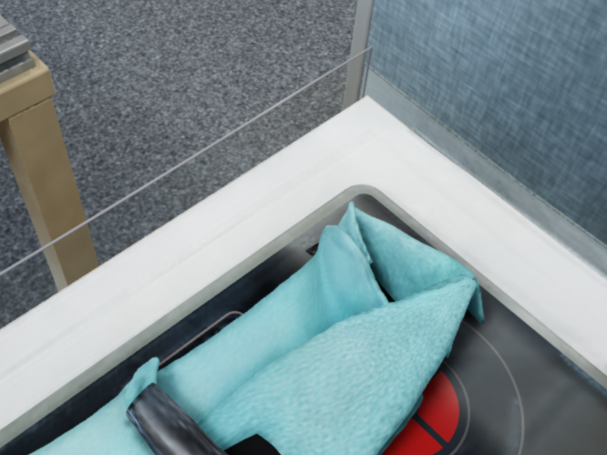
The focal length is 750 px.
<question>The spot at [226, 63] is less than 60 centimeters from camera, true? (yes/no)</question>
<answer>No.</answer>
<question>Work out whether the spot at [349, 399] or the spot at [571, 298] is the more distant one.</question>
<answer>I think the spot at [571, 298].</answer>
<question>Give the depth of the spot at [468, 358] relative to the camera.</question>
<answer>That's 34.2 centimeters.</answer>
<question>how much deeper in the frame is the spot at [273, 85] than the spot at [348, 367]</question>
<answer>Around 91.6 centimeters, I think.</answer>
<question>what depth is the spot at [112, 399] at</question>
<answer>It's about 31.2 centimeters away.</answer>
